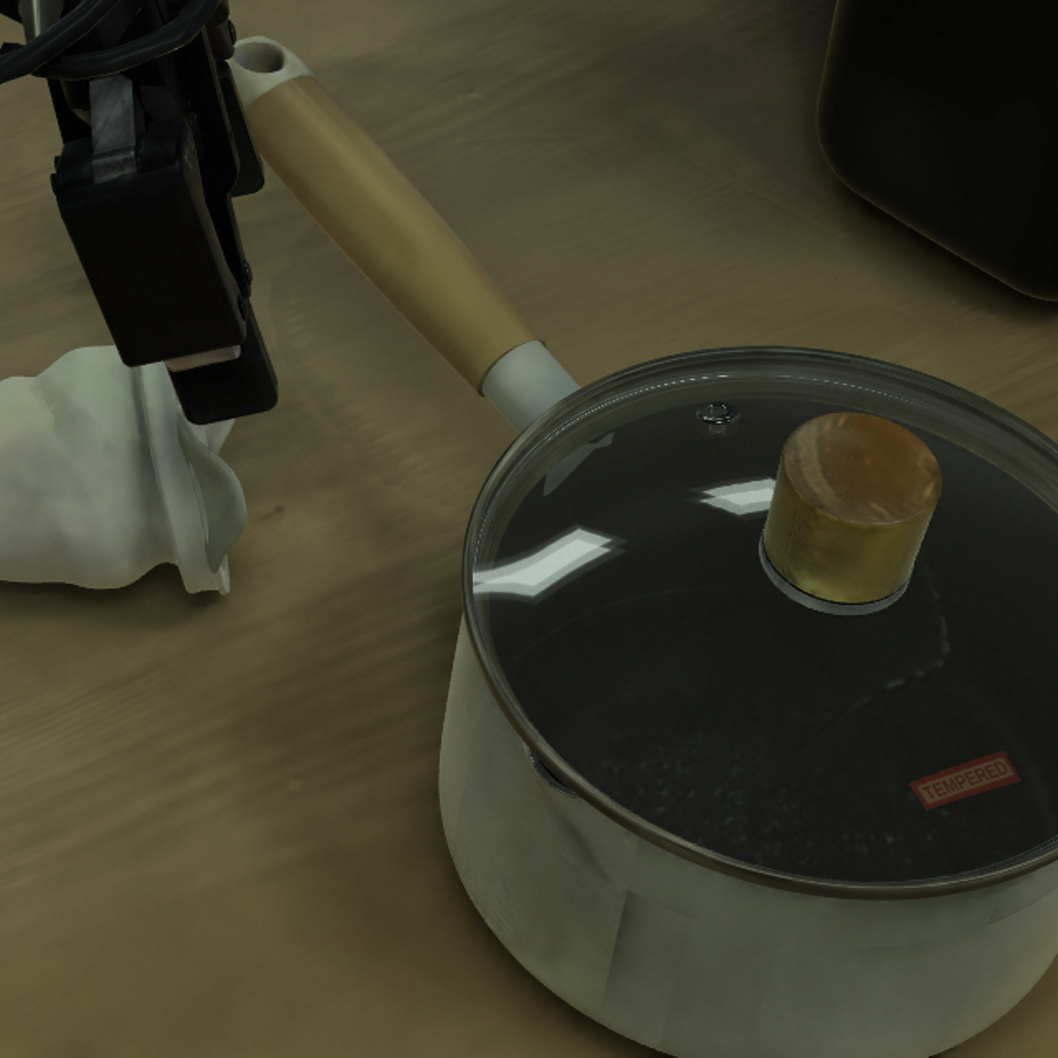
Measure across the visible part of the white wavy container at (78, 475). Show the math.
Physical size ≈ 5.9 cm
Edges: (73, 583), (84, 347)
Apparent size = √((84 − 73)² + (583 − 347)²) = 236 px
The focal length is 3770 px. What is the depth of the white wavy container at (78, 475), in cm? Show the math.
Distance = focal length × physical size / apparent size = 3770 × 5.9 / 236 = 94.2 cm
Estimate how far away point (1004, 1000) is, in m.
0.89
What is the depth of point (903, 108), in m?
1.06
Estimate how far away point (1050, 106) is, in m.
1.02
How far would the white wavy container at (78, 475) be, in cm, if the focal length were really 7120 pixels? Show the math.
Distance = focal length × physical size / apparent size = 7120 × 5.9 / 236 = 178.0 cm
